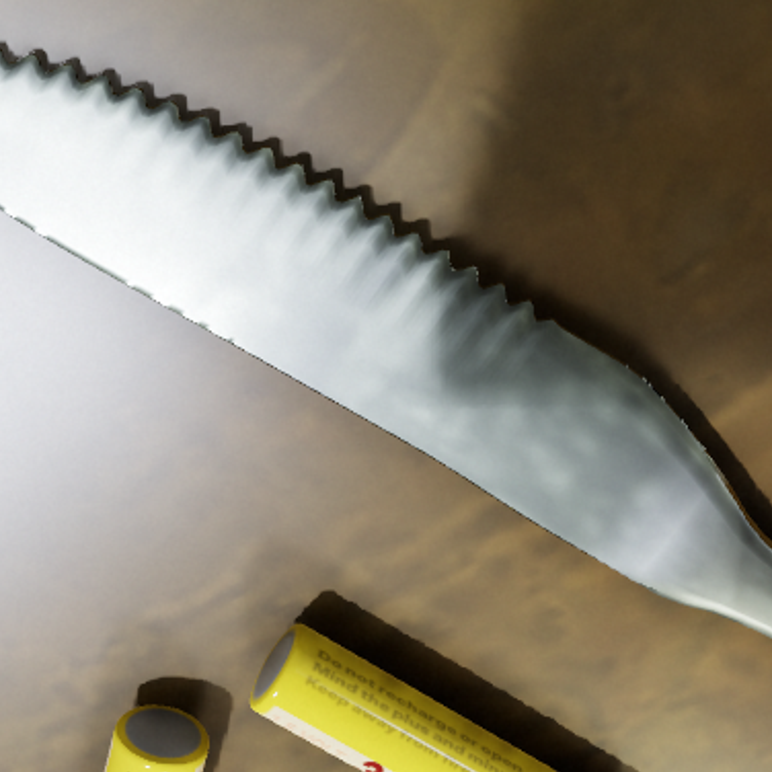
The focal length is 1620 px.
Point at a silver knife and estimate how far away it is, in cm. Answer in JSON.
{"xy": [516, 405], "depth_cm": 15.8}
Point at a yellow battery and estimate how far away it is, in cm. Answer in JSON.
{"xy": [382, 746], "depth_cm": 16.7}
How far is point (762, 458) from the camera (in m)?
0.16
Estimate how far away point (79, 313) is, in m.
0.16
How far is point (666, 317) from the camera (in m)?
0.16
